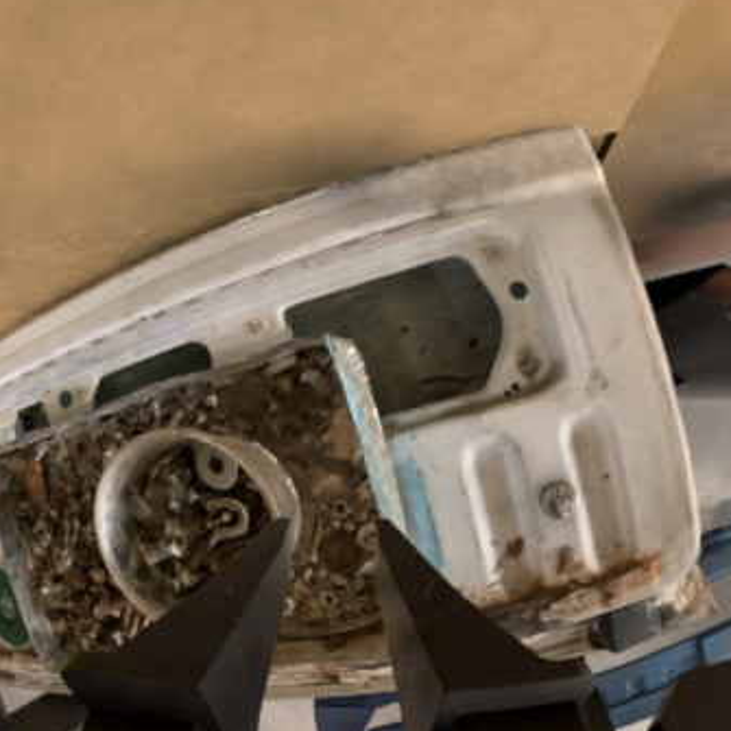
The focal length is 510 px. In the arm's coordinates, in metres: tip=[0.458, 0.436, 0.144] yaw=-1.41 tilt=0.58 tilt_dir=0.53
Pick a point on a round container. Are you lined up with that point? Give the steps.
Round container: pixel (116, 550)
Where the gripper would land: (415, 456)
Offset right in the picture ≈ -0.195 m
Offset up in the picture ≈ -0.065 m
Picture right, in the arm's axes = (cos(yaw), sin(yaw)) = (cos(-1.41), sin(-1.41)) = (0.160, -0.987)
Picture up, in the arm's axes = (-sin(yaw), cos(yaw)) = (0.987, 0.160)
Move = offset right * picture right + offset up * picture up = -0.195 * (0.160, -0.987) + (-0.065) * (0.987, 0.160) = (-0.095, 0.182) m
Goal = tip + move = (0.458, 0.436) + (-0.095, 0.182) = (0.363, 0.618) m
Length of the move = sqrt((-0.095)^2 + 0.182^2) = 0.205 m
Lined up (within 0.02 m)? 0.205 >= 0.02, so no
